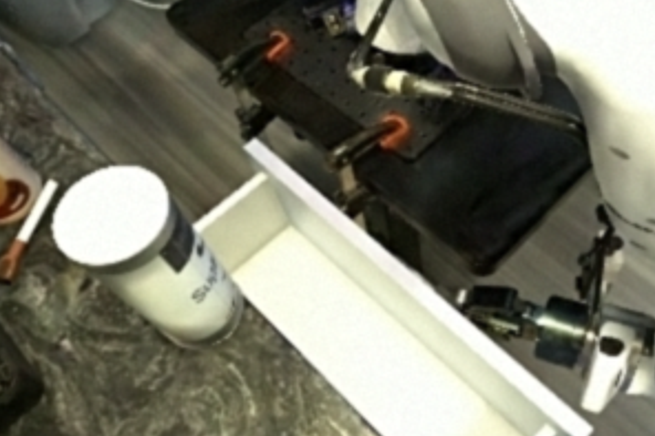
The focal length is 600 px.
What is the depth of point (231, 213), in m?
0.71
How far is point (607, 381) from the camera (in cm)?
58.0
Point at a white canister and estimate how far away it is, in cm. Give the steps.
Pixel: (164, 284)
Opposite edges: (137, 311), (213, 254)
Span in the image = √((213 - 137)² + (311 - 254)²) = 95 px
Physical span ≈ 7.2 cm
Depth = focal length × physical span / span in the image = 600 × 7.2 / 95 = 45.5 cm
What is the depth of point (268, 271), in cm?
79.5
